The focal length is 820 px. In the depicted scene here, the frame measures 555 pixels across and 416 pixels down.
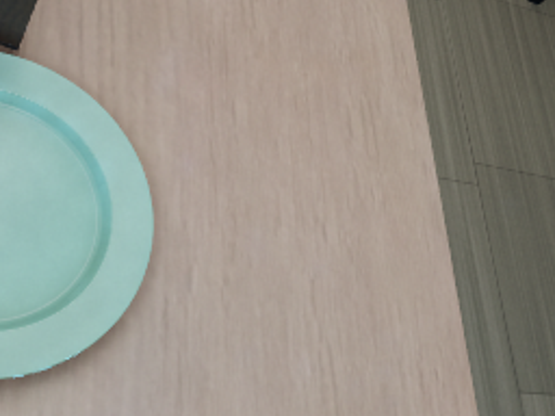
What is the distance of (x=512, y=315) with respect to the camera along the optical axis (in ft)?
5.66

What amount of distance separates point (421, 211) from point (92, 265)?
1.067 feet

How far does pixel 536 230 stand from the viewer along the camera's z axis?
1861 millimetres

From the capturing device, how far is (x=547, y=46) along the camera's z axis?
7.093ft

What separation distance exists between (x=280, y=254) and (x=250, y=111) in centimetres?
13.3

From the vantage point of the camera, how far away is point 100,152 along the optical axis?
617 millimetres

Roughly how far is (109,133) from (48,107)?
0.05 meters

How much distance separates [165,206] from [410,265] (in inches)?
9.08

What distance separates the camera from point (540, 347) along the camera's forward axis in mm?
1726

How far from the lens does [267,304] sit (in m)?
0.65

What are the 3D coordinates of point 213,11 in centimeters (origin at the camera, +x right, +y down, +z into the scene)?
(-5.9, -17.9, 74.7)

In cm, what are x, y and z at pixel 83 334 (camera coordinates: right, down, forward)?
(-13.2, 8.6, 55.2)

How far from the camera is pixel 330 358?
659mm

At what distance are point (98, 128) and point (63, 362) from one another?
181 millimetres

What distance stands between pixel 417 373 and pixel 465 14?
1.53 meters

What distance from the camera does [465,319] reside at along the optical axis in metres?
1.66

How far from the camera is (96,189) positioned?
24.06 inches

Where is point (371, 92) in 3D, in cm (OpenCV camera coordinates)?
(8.9, -11.2, 80.2)
